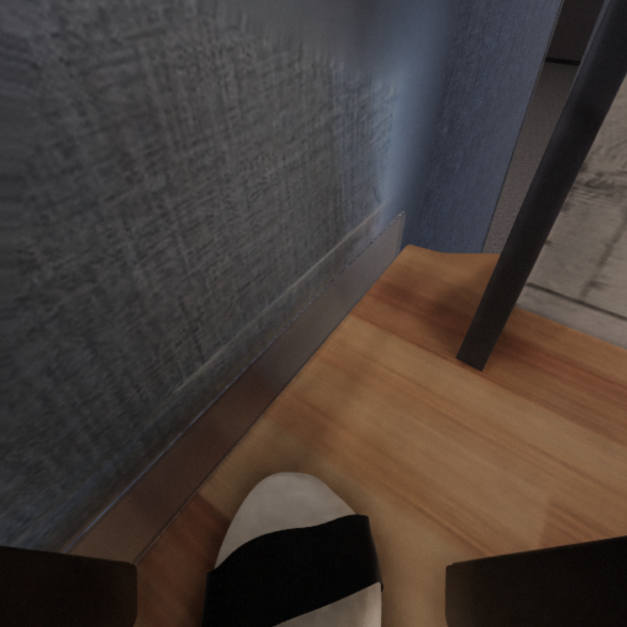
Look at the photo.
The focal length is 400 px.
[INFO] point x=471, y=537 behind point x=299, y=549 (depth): 3.4 centimetres
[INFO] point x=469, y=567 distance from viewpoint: 8.0 centimetres
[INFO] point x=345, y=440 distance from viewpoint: 14.5 centimetres
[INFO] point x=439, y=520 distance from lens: 12.9 centimetres
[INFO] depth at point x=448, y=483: 13.6 centimetres
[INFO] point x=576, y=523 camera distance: 12.9 centimetres
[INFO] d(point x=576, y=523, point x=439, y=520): 4.0 centimetres
